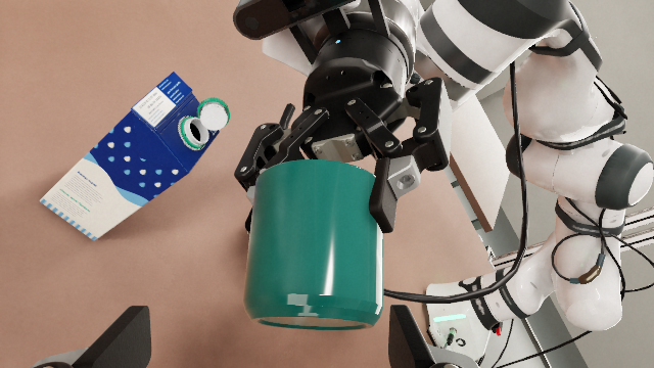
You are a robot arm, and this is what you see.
Query: how to center the jaws on the green mug? left or right, up or down, how much
Reply in plain English.
Result: Correction is 15 mm to the right and 16 mm up.
Query: How far must the jaws travel forward to reach the level of the green mug? Reply in plain English.
Result: Close to 23 mm.
Query: Which way, up or down in the wrist camera picture, should the jaws move so they point straight at the surface at column 342, row 247? Reply in plain English.
Result: Move the hand up.
Query: Give the horizontal offset in the image from the fingertips to the surface at column 439, row 72. Reply in plain English.
Result: 136 mm to the right or so.
Query: As viewed from the wrist camera, by how much is the surface at column 439, row 72 above or below the gripper's line? Reply in plain English.
Result: 119 mm up.
Query: What does the arm have to do, in the gripper's frame, to bring its fingertips to the surface at column 92, row 181? Reply in plain English.
Result: Estimate: 204 mm to the left, 13 mm up and 253 mm forward.
Query: is the gripper right of the surface at column 342, row 247
Result: No.
